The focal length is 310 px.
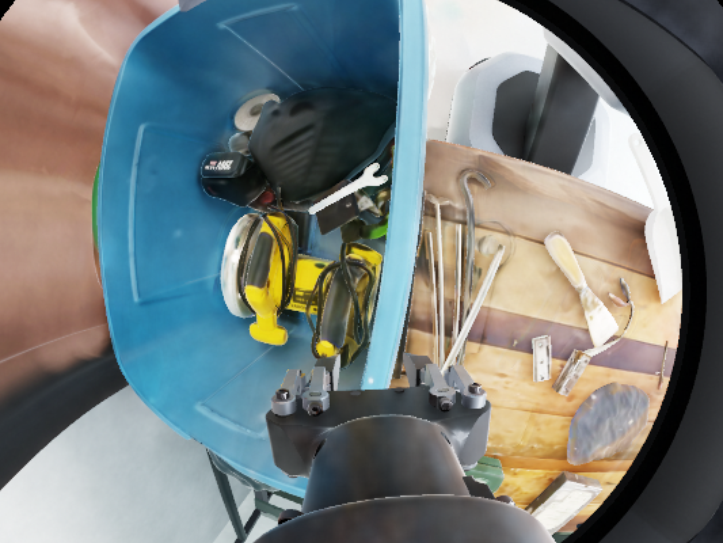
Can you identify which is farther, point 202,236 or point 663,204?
point 202,236

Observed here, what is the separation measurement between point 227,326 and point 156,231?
29.5 centimetres

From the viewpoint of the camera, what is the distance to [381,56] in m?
0.400

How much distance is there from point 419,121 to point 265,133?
376mm

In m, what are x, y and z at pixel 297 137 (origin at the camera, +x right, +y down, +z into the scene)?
(-0.113, -0.238, 0.511)

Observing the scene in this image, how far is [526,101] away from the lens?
0.679 meters

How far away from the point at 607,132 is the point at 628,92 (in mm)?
1027

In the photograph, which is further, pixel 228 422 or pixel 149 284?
pixel 149 284

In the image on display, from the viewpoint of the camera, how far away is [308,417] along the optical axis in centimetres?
11.1

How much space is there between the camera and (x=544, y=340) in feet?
1.114

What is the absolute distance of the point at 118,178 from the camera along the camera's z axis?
401mm

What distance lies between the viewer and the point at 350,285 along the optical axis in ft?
1.559

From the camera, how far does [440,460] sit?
66 mm

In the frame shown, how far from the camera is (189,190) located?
546mm

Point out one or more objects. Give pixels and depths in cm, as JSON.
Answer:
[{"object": "black external hard drive", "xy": [343, 208], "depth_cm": 61.5}, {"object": "black ribbed shell", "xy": [330, 125], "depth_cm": 49.4}, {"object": "putty knife", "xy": [601, 327], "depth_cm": 32.3}]

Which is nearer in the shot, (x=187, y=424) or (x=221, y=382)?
(x=187, y=424)

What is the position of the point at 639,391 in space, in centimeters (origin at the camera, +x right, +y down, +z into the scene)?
(42.3, 17.7, 31.1)

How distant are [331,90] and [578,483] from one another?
781mm
